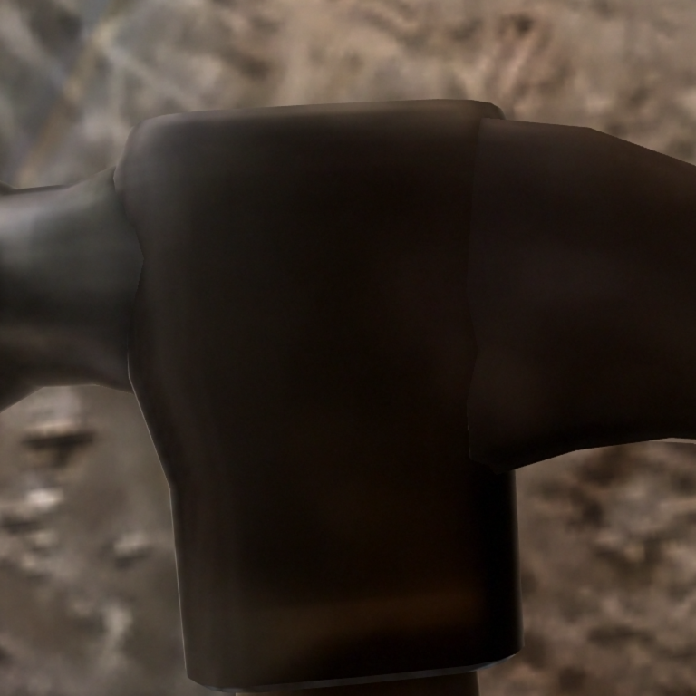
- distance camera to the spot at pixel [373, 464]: 5.4 centimetres
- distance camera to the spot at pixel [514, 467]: 5.5 centimetres
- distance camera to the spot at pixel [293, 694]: 5.6 centimetres
